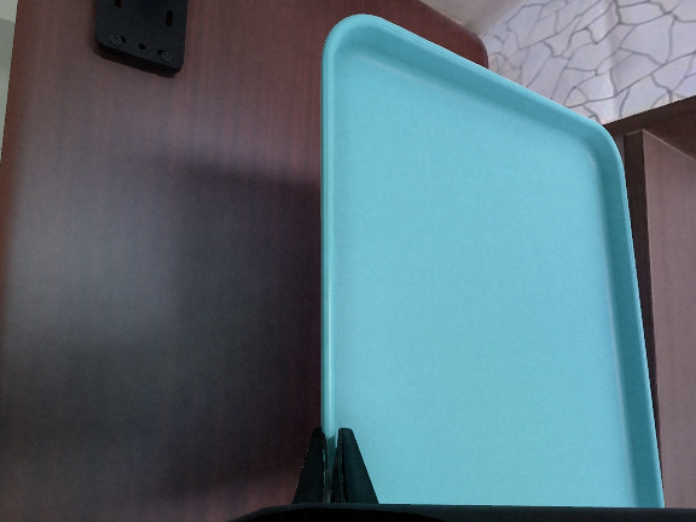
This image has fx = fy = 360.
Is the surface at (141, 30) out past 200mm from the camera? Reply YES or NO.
YES
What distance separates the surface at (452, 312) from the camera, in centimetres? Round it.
16cm
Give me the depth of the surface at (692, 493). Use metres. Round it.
0.30m
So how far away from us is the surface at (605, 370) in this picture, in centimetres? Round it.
23cm
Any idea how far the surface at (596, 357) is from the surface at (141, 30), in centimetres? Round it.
42cm
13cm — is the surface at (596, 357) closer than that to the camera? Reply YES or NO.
NO
